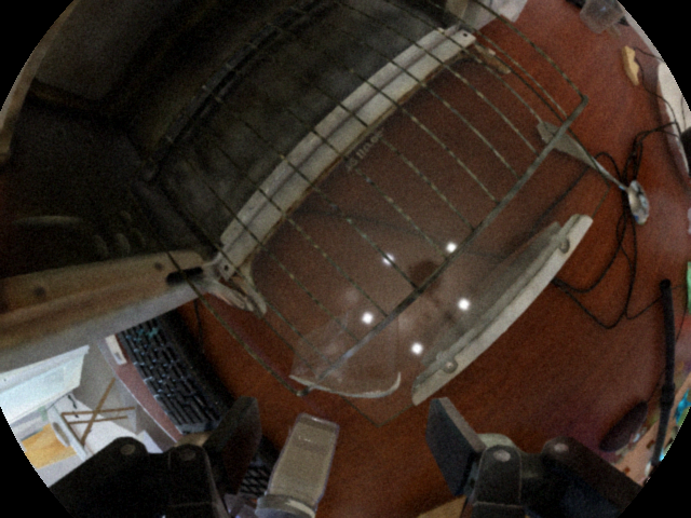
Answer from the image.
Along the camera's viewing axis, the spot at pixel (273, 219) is 7 in out.
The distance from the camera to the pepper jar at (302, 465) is 6 in.
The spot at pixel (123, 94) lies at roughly 6 in from the camera.
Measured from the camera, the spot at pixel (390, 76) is 6 in away.
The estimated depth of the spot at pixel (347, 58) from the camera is 6 in.
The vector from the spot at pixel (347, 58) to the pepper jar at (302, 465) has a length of 12 in.
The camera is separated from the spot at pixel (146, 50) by 5 in.
